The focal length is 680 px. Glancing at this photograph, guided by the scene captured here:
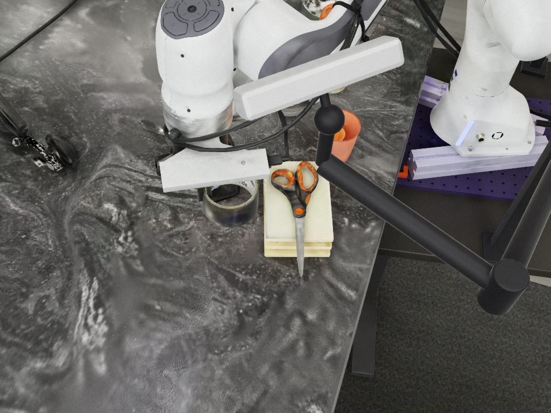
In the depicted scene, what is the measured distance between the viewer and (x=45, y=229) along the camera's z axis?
3.730 feet

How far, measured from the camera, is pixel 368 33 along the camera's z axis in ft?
4.74

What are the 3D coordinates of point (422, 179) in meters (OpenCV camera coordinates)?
(0.314, -0.057, 1.448)

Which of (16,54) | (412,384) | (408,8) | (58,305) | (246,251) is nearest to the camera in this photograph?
(58,305)

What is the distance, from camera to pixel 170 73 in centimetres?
76.1

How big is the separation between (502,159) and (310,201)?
1.776 feet

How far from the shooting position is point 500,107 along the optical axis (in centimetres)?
136.7

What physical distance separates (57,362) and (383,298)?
134.4 cm

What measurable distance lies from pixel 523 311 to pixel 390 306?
42.8 centimetres

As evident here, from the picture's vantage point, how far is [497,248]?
4.452 ft

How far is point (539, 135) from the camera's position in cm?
148.4

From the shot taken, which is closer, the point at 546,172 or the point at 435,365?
the point at 546,172

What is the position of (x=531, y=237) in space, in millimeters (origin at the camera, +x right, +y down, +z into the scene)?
(301, 36, 796)

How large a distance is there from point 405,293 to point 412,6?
100.6cm

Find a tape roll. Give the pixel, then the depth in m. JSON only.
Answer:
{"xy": [249, 208], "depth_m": 1.014}

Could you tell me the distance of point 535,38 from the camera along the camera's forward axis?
1.12 meters

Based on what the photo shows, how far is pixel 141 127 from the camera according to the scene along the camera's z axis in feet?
4.17

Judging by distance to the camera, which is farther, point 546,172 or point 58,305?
point 58,305
